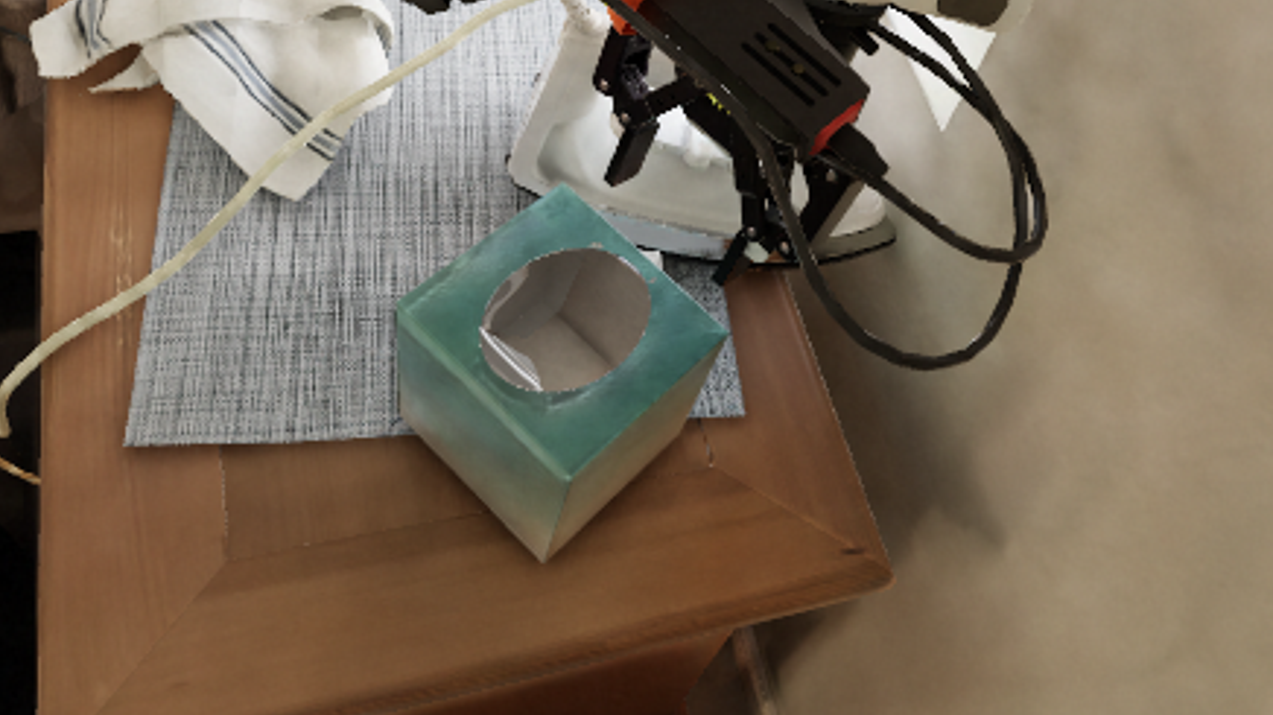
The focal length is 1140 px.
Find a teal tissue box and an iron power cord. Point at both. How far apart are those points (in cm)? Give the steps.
Teal tissue box: pixel (570, 404), depth ≈ 50.7 cm
Iron power cord: pixel (150, 284), depth ≈ 58.7 cm
Gap in the image plane ≈ 23.4 cm
Depth gap = 58.7 - 50.7 = 8.0 cm
Distance = √(gap in the image plane² + depth gap²) = √(23.4² + 8.0²) = 24.7 cm
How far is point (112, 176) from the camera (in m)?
0.669
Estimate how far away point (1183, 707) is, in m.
0.529
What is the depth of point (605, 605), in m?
0.590
